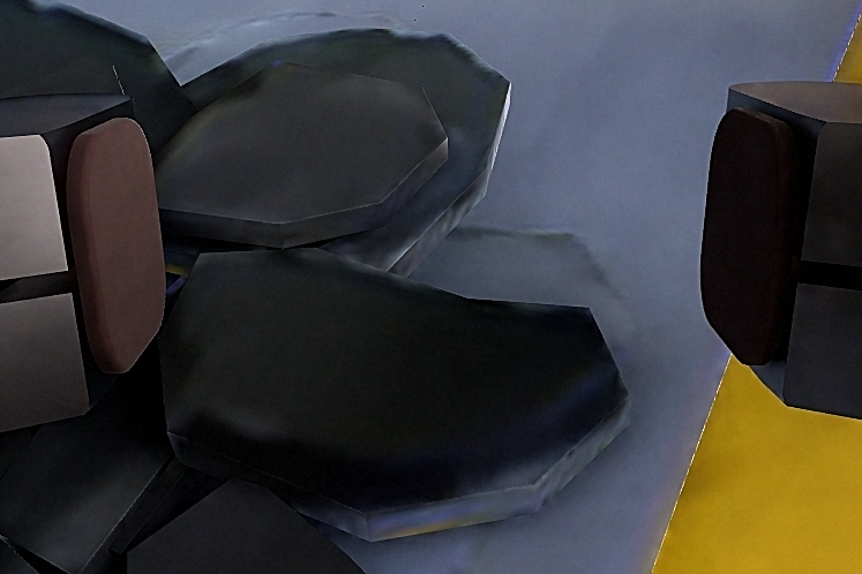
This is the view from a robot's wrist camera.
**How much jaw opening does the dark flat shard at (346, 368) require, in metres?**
0.066

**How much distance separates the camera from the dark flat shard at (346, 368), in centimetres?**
14.7

